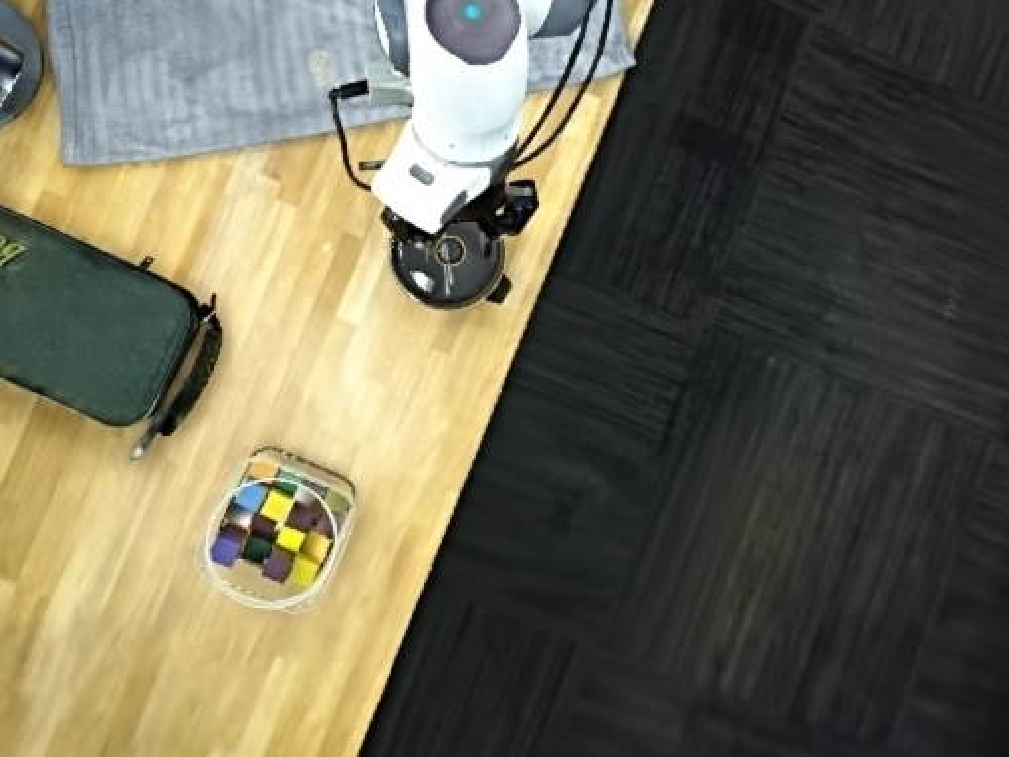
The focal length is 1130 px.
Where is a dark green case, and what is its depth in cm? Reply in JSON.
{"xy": [113, 318], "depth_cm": 113.8}
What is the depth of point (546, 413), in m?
2.03
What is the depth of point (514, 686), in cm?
200.3
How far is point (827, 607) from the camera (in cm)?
210.3
